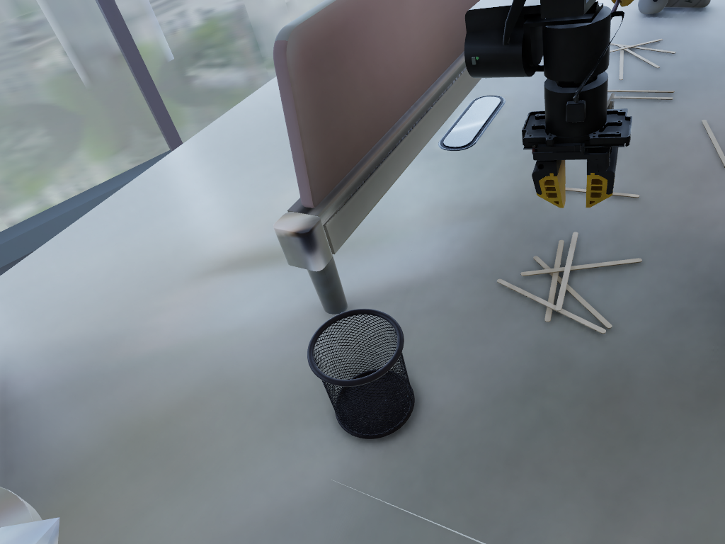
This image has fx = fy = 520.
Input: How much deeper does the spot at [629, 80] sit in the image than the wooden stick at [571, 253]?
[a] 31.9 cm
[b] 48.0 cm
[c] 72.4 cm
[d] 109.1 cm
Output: [a]
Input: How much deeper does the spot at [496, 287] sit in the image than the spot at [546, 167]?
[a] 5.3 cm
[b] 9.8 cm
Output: [b]
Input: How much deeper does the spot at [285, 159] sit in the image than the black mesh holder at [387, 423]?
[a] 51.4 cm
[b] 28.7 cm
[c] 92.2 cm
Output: [a]
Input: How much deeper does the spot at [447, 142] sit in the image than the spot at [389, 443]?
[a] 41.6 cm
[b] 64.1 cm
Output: [a]
